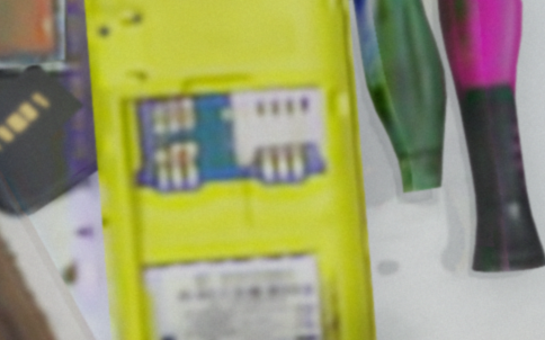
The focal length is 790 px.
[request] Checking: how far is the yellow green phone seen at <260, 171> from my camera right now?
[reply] 0.142 metres
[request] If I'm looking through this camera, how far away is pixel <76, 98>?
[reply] 0.153 metres
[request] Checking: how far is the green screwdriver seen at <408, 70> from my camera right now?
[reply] 0.143 metres
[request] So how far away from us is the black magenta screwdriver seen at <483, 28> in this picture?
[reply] 0.146 metres
